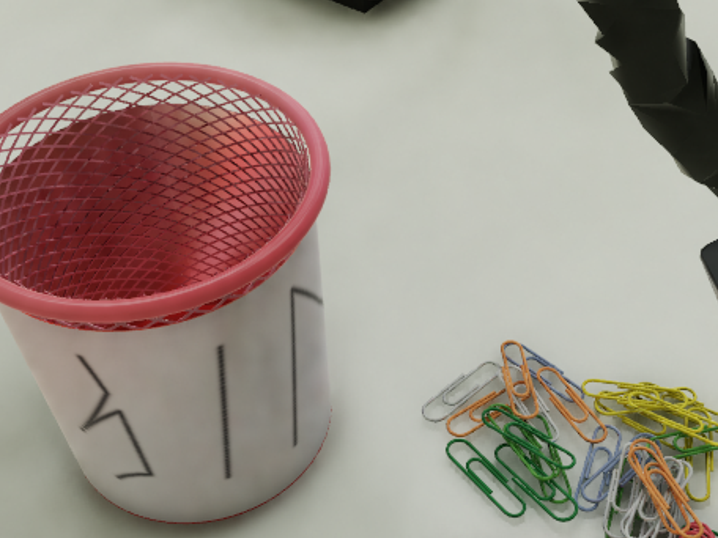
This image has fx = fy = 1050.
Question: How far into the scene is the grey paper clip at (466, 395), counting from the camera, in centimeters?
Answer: The camera is 31.9 cm from the grey paper clip at (466, 395).

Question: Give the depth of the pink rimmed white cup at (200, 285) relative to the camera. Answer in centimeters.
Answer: Roughly 22.4 cm from the viewpoint.

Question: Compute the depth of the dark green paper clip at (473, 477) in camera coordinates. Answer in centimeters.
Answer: I'd estimate 29.8 cm.

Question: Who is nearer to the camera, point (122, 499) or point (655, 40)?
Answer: It's point (655, 40).

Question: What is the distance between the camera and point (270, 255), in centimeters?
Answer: Close to 23.1 cm.

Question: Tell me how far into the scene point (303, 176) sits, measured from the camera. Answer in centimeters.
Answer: Roughly 27.3 cm.

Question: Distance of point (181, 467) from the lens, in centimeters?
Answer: I'd estimate 27.2 cm.

